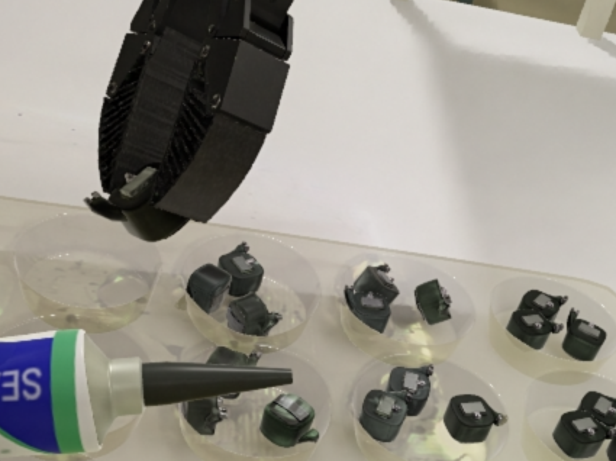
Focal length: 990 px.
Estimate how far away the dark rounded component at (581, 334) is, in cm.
81.7
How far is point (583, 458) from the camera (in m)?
0.687
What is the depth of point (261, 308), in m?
0.702
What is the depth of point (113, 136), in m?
0.419
